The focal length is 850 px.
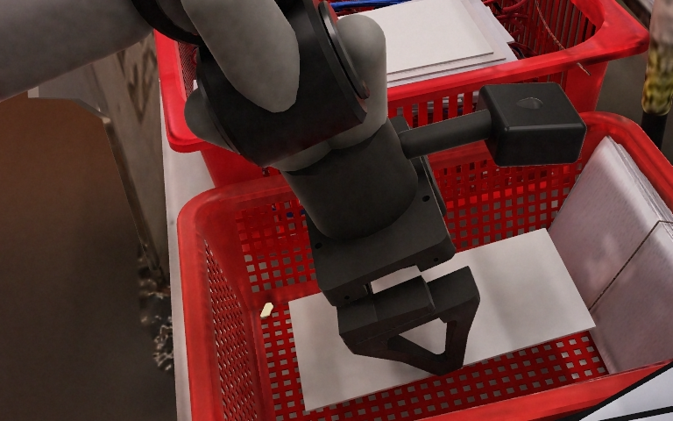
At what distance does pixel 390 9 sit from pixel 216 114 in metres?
0.306

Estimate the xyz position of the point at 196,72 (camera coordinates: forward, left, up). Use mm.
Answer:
(330, 54, 54)

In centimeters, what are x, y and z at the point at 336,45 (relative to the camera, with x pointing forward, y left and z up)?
(31.5, 0.0, 6.1)

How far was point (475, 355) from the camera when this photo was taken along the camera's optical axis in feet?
1.505

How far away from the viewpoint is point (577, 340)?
52.5 cm

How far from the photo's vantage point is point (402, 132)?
0.403 m

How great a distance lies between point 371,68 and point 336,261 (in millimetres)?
106

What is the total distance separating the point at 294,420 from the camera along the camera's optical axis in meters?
0.503

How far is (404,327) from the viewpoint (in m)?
0.395

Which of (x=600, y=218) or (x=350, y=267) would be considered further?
(x=600, y=218)

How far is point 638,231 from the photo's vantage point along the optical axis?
19.52 inches

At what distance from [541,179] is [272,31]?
0.308 meters

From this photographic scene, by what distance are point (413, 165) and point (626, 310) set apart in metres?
0.168

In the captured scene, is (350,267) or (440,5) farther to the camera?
(440,5)

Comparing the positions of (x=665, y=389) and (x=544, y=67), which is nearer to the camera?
(x=665, y=389)

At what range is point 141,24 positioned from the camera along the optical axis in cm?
31.2

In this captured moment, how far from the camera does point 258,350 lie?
54.6 centimetres
